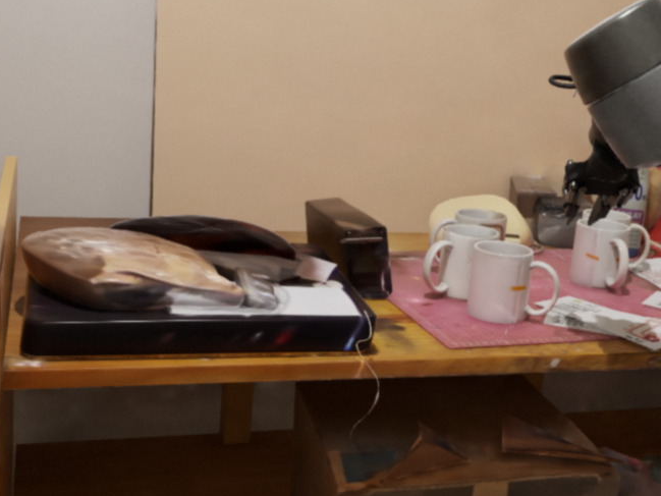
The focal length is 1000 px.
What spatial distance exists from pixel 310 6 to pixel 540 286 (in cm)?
63.7

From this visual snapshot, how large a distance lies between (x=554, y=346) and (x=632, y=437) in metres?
0.86

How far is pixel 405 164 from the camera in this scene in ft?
6.00

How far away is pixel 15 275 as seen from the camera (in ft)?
4.63

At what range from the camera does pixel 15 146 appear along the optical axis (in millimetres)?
1712

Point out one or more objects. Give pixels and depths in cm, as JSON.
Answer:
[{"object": "white mug", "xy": [595, 266], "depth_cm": 155.5}, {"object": "flat black box", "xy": [157, 331], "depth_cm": 114.1}, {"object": "pink cutting mat", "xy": [467, 332], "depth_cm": 131.2}]

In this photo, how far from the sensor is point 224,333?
1161 millimetres

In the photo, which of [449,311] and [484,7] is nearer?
[449,311]

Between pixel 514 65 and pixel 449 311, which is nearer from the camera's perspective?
pixel 449 311

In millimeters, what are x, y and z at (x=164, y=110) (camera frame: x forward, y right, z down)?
(1699, -281, -233)

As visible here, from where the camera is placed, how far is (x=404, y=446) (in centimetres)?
146.4

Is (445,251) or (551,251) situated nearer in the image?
(445,251)

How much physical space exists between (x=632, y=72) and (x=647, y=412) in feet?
5.34

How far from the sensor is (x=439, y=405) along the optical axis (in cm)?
160.5

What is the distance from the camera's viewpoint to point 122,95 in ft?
5.69

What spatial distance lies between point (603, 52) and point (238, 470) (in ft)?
4.14

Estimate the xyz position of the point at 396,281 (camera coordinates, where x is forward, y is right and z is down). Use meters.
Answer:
(1.518, 0.101, 0.051)

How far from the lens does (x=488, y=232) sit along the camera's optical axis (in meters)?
1.48
